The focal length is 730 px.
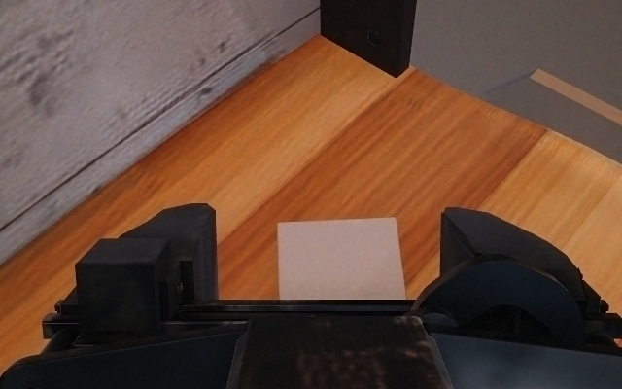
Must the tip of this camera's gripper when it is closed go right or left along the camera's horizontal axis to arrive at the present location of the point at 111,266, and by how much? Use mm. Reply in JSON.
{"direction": "left", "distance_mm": 36}

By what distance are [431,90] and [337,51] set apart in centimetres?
4.4

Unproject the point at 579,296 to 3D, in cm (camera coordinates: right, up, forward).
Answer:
(4.4, -1.7, 11.9)

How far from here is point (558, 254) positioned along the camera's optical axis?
5.19 inches

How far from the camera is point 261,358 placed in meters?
0.10

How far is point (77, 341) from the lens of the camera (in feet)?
0.39

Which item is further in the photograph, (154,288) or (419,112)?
(419,112)

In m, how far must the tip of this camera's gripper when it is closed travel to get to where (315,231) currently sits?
0.007

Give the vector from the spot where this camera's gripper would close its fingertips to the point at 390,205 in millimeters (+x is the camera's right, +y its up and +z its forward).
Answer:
(24, 10, 87)

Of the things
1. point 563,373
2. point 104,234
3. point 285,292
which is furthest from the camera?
point 104,234

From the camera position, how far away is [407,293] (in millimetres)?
238

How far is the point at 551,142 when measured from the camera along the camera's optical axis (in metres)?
0.28

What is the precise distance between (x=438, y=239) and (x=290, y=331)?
15.3 cm

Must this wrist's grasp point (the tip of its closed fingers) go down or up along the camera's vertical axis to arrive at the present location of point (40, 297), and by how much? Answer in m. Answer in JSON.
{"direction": "down", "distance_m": 0.020}

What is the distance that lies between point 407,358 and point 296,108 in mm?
200

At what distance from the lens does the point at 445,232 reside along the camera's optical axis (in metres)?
0.16

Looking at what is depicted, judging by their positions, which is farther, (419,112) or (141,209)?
(419,112)

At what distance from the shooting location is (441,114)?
285 millimetres

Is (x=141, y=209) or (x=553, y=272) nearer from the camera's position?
(x=553, y=272)

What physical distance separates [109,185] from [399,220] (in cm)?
10.7

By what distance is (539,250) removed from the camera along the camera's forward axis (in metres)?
0.13

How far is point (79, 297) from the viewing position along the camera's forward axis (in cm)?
12.0

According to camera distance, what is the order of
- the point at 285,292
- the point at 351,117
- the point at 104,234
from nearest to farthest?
1. the point at 285,292
2. the point at 104,234
3. the point at 351,117

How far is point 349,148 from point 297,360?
0.605 feet

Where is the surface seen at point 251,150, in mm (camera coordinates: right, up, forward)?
(-23, 17, 276)

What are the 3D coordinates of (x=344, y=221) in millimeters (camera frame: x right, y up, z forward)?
(8, -7, 179)
